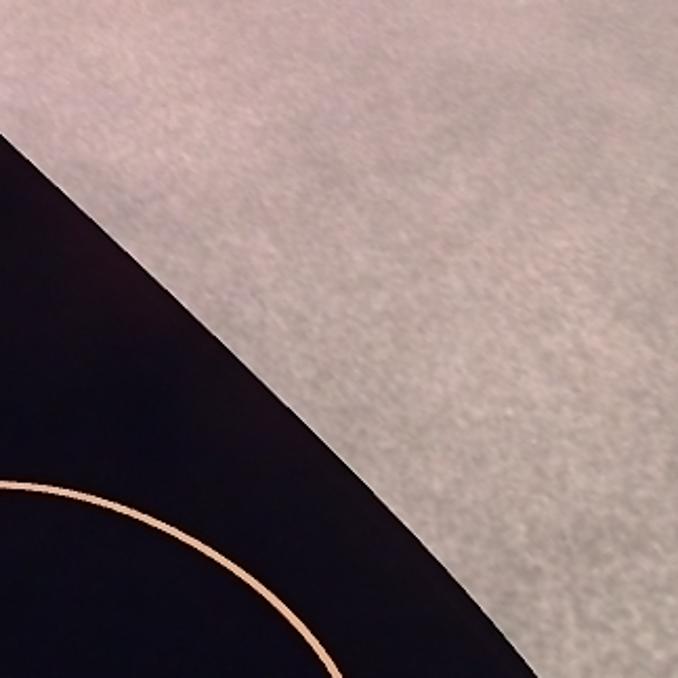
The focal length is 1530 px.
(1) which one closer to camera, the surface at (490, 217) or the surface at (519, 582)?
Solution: The surface at (519, 582)
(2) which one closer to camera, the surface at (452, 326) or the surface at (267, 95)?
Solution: The surface at (452, 326)
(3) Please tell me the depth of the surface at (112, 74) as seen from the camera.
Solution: 1.182 m
